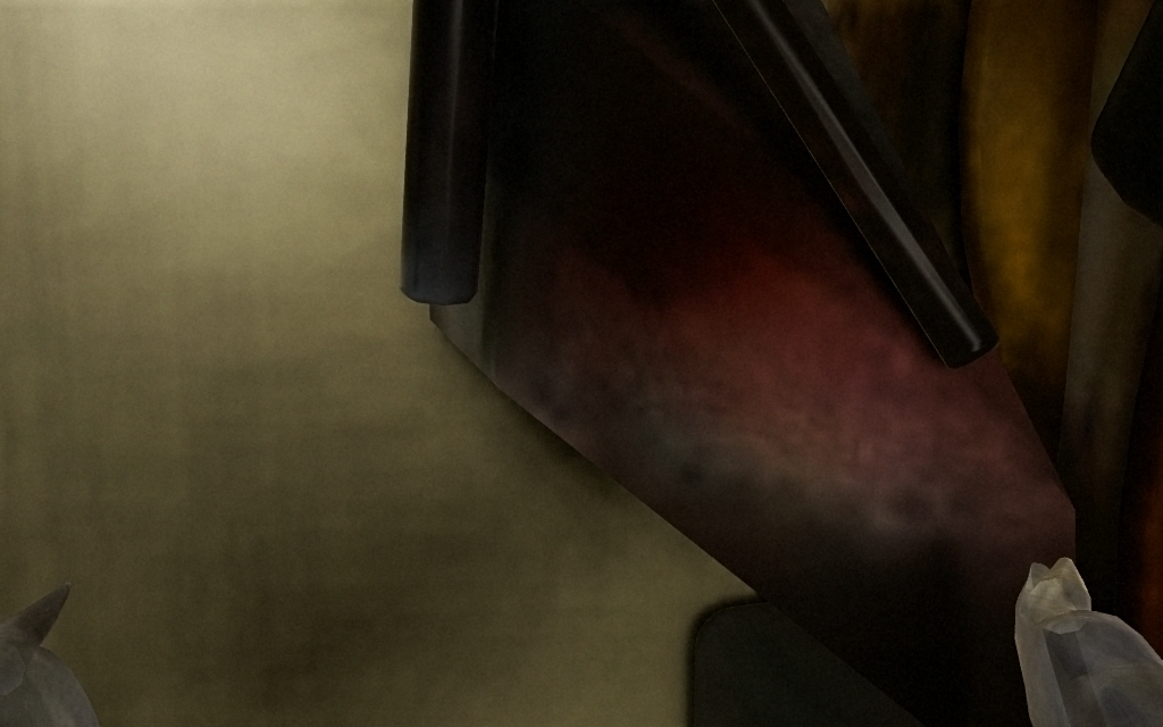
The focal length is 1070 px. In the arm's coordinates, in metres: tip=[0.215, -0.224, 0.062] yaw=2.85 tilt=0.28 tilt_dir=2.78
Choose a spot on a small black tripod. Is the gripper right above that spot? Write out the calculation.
Small black tripod: at (945, 304)
Going straight down, the gripper lands at: (397, 364)
Offset right in the picture ≈ 0.039 m
Offset up in the picture ≈ 0.027 m
Picture right, in the arm's axes = (cos(yaw), sin(yaw)) = (cos(2.85), sin(2.85)) = (-0.958, 0.287)
Picture up, in the arm's axes = (-sin(yaw), cos(yaw)) = (-0.287, -0.958)
Move = offset right * picture right + offset up * picture up = 0.039 * (-0.958, 0.287) + 0.027 * (-0.287, -0.958) = (-0.045, -0.015) m
New position = tip + move = (0.215, -0.224) + (-0.045, -0.015) = (0.170, -0.239) m
Distance to move = sqrt((-0.045)^2 + (-0.015)^2) = 0.047 m
Lined up (within 0.02 m)? 0.047 >= 0.02, so no
